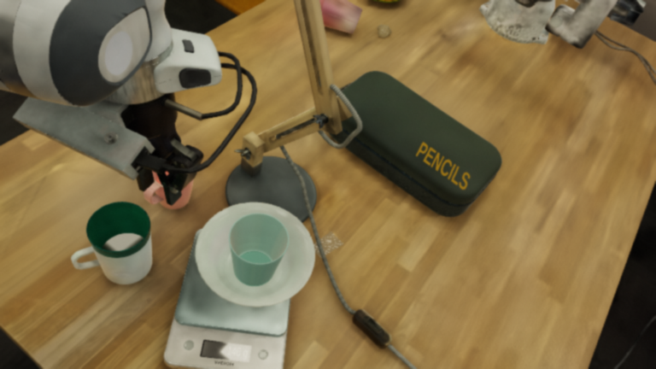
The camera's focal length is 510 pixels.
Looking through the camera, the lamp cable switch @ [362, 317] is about 71.3 centimetres away.
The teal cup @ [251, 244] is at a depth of 71.4 centimetres.
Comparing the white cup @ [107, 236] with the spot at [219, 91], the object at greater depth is the spot at [219, 91].
